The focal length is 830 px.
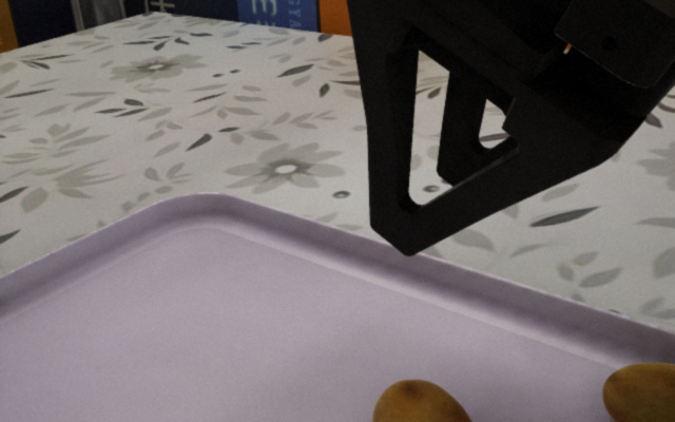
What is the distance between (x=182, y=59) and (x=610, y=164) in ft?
1.248

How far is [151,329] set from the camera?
0.315m

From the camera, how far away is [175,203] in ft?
1.283

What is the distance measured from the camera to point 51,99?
607 mm

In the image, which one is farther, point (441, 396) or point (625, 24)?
point (441, 396)

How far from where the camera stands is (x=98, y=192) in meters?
0.446

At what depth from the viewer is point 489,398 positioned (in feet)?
0.864

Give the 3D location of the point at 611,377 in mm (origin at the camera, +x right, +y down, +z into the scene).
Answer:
(79, 48, 241)

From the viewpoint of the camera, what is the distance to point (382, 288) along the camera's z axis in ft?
1.076

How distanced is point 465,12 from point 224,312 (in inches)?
7.46

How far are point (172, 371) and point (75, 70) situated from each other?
0.451m

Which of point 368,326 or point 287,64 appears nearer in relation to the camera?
point 368,326

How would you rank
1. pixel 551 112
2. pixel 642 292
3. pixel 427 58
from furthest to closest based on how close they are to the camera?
pixel 427 58
pixel 642 292
pixel 551 112

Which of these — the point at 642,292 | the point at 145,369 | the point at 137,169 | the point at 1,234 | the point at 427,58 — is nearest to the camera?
the point at 145,369

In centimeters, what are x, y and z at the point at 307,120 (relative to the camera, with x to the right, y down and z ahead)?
(-1.9, -5.7, 52.3)

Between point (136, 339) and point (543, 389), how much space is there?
0.148 metres

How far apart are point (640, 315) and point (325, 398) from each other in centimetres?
12.2

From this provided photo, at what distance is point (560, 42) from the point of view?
0.543 feet

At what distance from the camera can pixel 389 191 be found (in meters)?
0.214

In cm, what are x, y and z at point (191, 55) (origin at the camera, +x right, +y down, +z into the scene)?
(-12.1, -12.9, 69.0)

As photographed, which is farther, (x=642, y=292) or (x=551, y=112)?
(x=642, y=292)

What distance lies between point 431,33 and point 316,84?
0.425 metres

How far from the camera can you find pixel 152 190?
0.443 meters
